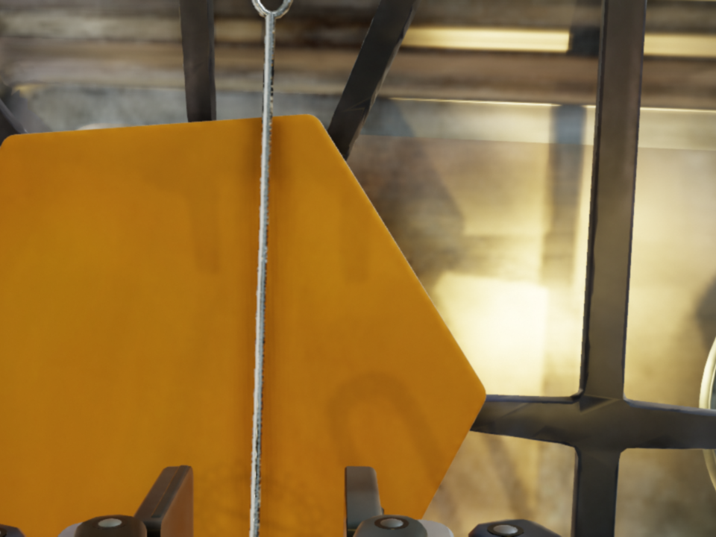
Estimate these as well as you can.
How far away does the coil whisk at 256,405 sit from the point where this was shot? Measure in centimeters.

The camera is 26.4 cm from the coil whisk at 256,405.

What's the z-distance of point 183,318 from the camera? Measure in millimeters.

I'd say 281 mm.

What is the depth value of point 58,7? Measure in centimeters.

About 33.7 cm.

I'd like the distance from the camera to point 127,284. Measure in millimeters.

Its depth is about 281 mm.

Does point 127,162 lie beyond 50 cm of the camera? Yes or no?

no

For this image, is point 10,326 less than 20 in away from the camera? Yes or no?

yes

